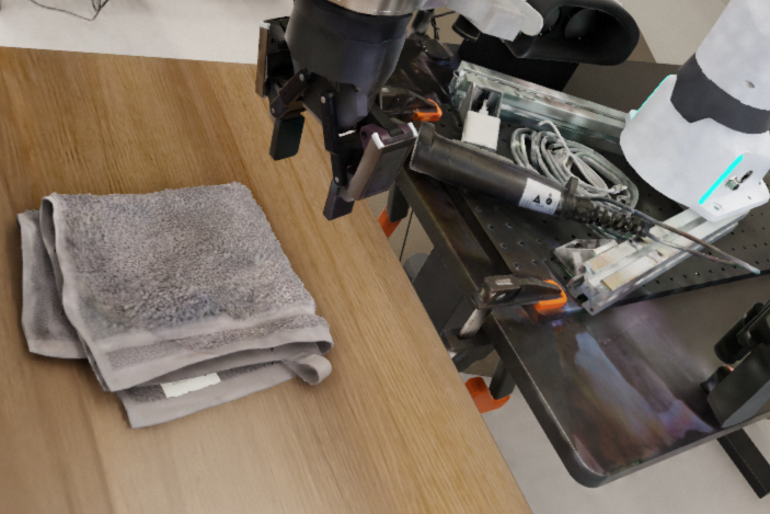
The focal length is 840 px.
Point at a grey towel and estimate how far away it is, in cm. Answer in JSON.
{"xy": [148, 297], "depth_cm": 60.2}
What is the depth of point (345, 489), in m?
0.594
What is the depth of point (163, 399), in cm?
57.4
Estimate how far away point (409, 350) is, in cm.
71.1
